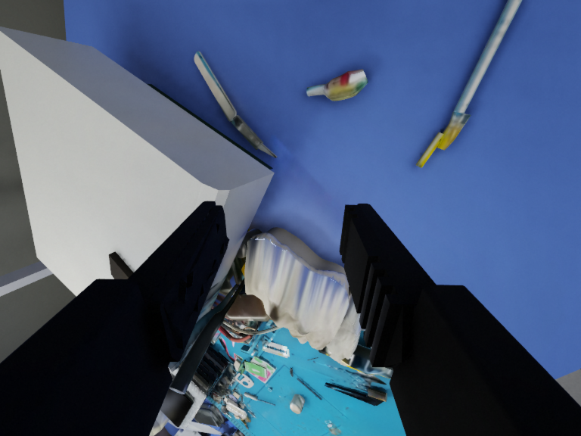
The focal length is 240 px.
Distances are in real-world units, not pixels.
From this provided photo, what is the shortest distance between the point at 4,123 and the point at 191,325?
736 millimetres

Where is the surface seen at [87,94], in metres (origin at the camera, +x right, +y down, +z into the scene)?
(-0.133, -0.081, 0.159)

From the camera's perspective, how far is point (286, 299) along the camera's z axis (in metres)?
0.23

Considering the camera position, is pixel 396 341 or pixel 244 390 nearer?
pixel 396 341

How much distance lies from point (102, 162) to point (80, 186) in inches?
1.89

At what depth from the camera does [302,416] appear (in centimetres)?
37.6

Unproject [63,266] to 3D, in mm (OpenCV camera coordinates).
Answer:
(-263, 57, 282)

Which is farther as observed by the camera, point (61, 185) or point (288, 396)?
point (288, 396)

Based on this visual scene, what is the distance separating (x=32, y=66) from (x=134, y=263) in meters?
0.16

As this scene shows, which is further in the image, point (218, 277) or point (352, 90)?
point (218, 277)

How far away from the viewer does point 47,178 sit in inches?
8.75

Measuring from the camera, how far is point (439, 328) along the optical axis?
30mm

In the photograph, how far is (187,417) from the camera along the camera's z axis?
41.3cm

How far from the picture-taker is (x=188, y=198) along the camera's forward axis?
149 mm

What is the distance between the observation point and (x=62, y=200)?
22.5 cm

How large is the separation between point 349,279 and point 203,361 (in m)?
0.42

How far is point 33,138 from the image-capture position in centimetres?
20.8
